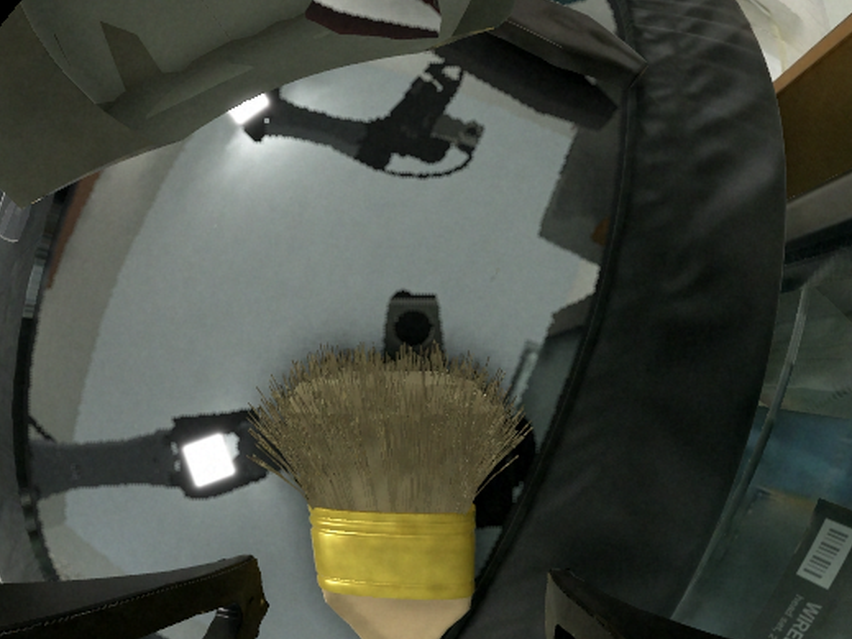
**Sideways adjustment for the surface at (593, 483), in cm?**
5.5 cm right

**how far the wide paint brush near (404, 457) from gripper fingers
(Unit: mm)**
approximately 33 mm

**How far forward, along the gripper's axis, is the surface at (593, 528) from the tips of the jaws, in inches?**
approximately 1.2 in

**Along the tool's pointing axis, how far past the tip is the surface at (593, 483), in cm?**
approximately 3.2 cm

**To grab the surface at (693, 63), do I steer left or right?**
right

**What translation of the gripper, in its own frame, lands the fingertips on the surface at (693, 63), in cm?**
11.0 cm right, 17.4 cm up and 4.8 cm forward

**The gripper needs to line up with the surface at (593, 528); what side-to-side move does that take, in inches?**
2.2 in right

